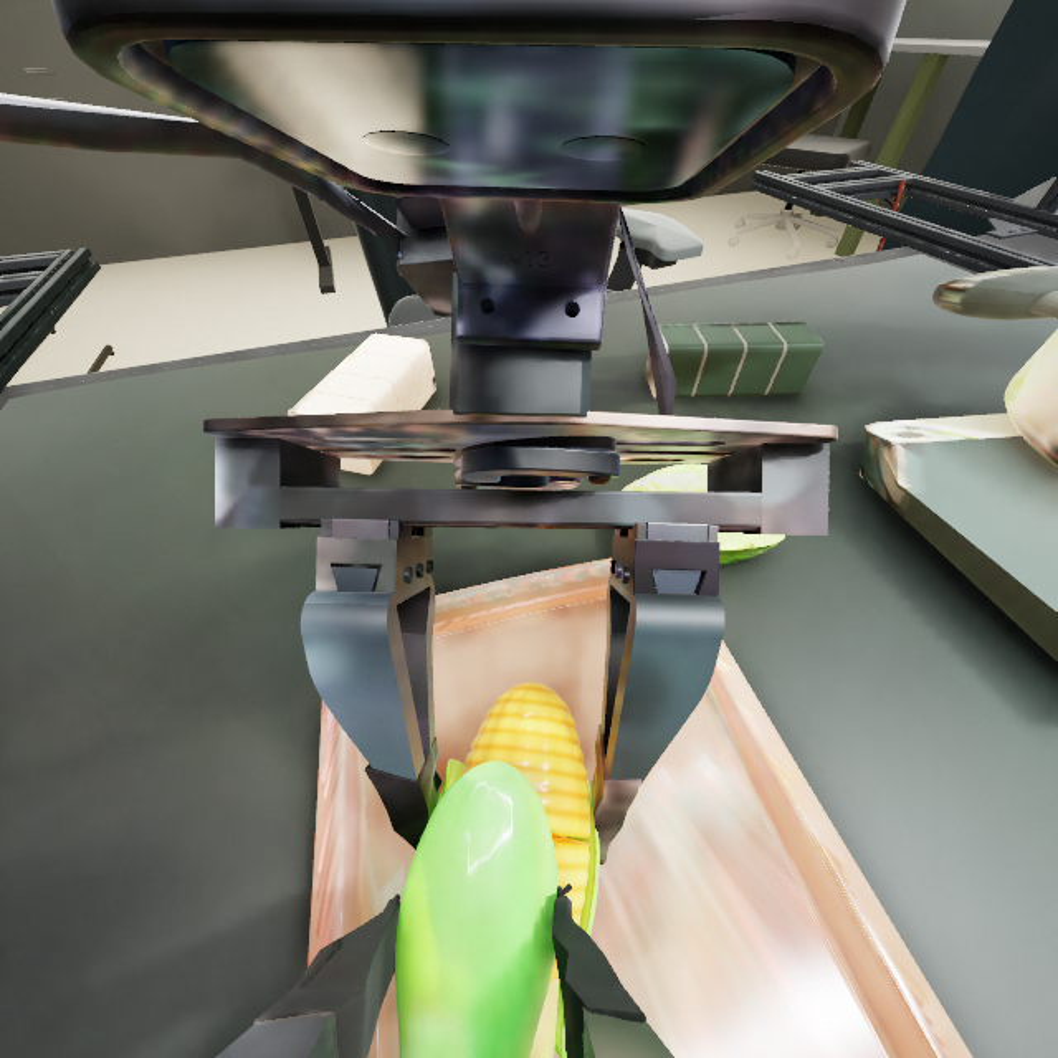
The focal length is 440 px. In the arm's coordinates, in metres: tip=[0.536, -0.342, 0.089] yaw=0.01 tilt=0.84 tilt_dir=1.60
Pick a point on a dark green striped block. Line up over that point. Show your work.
Dark green striped block: pixel (695, 366)
Going straight down, the gripper lands at: (478, 902)
Error right in the image ≈ 0.114 m
Error up in the image ≈ 0.257 m
Image right, in the arm's axes = (cos(yaw), sin(yaw)) = (cos(0.01), sin(0.01)) = (1.000, 0.010)
Image up, in the arm's axes = (-sin(yaw), cos(yaw)) = (-0.010, 1.000)
Move = error right * image right + error up * image up = 0.114 * (1.000, 0.010) + 0.257 * (-0.010, 1.000) = (0.111, 0.258) m
New position = tip + move = (0.536, -0.342) + (0.111, 0.258) = (0.647, -0.084) m
Distance to move = sqrt(0.111^2 + 0.258^2) = 0.281 m
Lined up already (within 0.02 m)? 0.281 >= 0.02, so no
